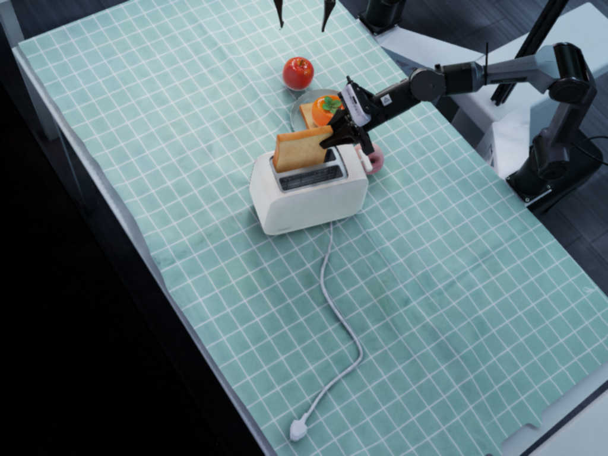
| the point at (348, 296) camera depth (meters) | 1.37 |
| camera-to-white power cord at (296, 430) distance (meters) | 1.20 |
| the point at (252, 202)/the point at (309, 1) farther from lens | point at (309, 1) |
| lens-to-point at (101, 34) distance (meters) | 1.61 |
| the point at (24, 85) range from camera (meters) | 2.41 |
| far object the red apple at (298, 67) vs the point at (103, 348) | point at (103, 348) |
| the point at (389, 428) camera range (meters) | 1.26 |
